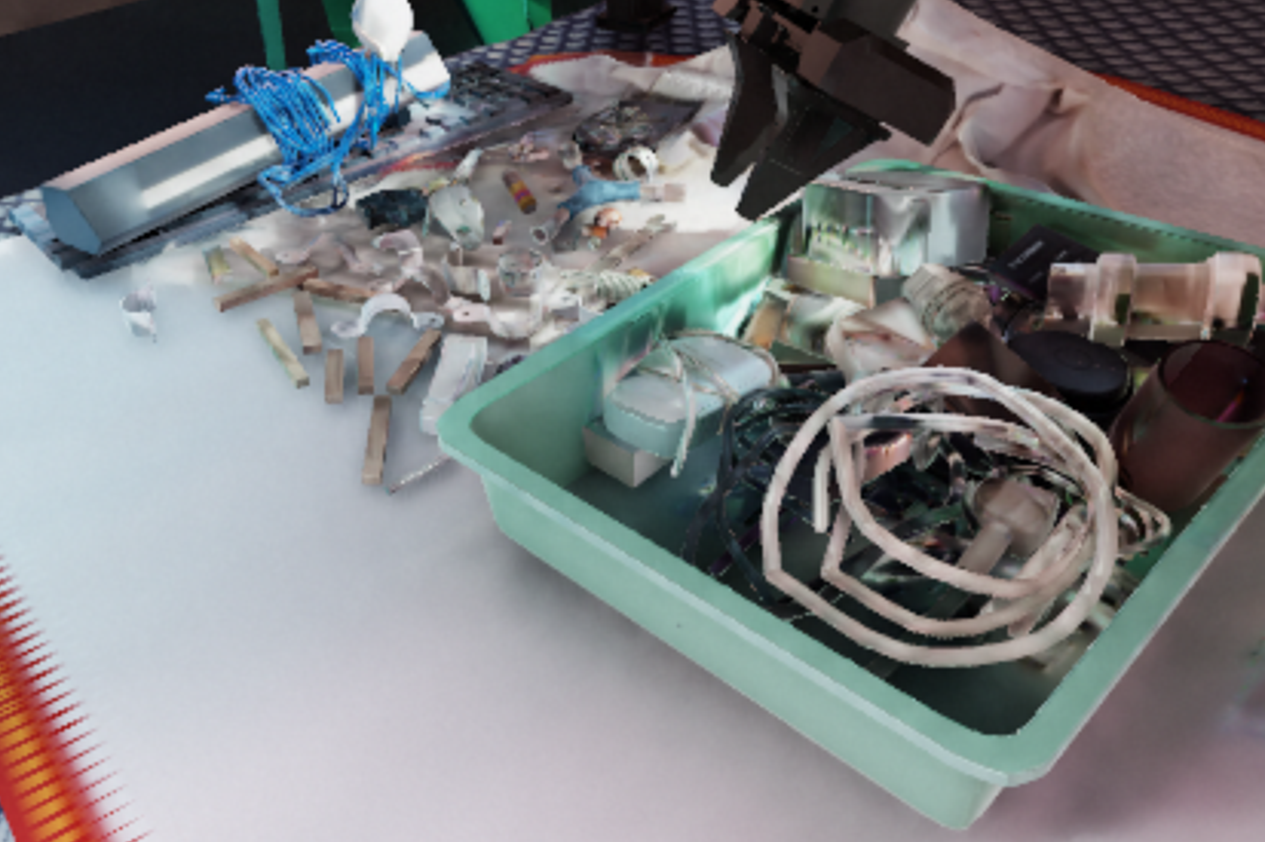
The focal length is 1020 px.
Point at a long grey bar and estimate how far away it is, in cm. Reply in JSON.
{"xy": [114, 197], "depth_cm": 67.9}
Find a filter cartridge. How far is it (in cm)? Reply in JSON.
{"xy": [1076, 307], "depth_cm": 50.2}
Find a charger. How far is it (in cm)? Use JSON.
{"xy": [715, 365], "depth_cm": 51.5}
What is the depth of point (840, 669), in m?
0.336
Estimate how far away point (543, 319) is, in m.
0.632
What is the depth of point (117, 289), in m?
0.697
